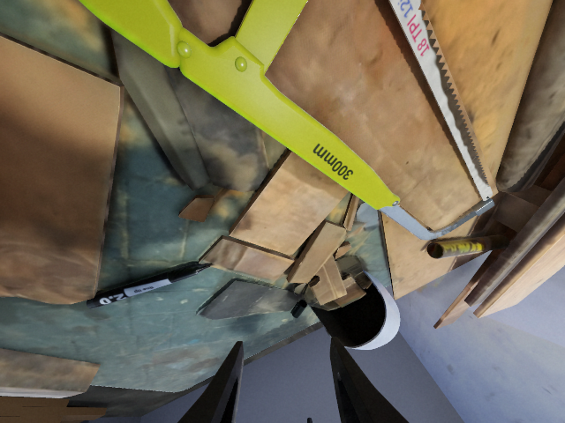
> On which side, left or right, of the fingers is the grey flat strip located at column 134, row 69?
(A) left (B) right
A
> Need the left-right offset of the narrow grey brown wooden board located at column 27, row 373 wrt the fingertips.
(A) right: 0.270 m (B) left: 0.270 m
B
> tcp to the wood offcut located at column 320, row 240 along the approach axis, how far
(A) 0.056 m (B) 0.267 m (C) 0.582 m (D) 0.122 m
D
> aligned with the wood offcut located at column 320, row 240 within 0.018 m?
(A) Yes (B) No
B
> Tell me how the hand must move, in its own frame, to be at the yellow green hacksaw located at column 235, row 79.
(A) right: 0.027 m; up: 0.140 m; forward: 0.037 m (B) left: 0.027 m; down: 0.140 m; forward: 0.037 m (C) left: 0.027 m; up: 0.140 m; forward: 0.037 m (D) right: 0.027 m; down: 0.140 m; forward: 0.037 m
C
